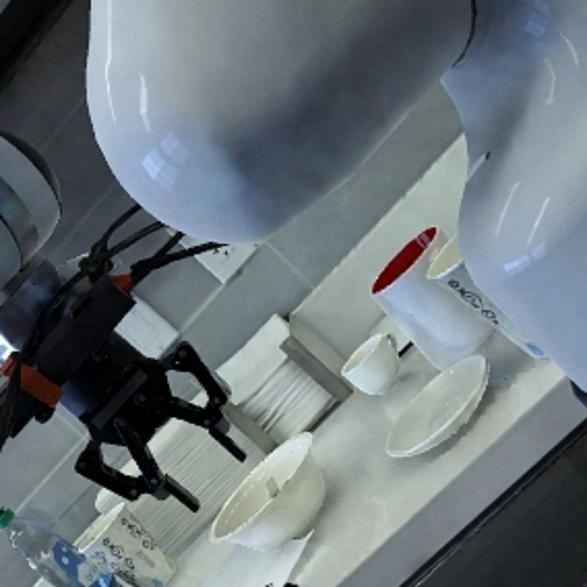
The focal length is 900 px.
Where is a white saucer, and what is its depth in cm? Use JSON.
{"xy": [453, 389], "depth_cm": 82.9}
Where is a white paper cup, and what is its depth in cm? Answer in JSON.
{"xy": [135, 557], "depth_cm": 119.1}
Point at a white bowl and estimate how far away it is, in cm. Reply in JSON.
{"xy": [288, 468], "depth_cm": 100.0}
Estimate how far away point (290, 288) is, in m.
1.29
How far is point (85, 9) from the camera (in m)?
1.20
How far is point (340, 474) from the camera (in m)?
0.95
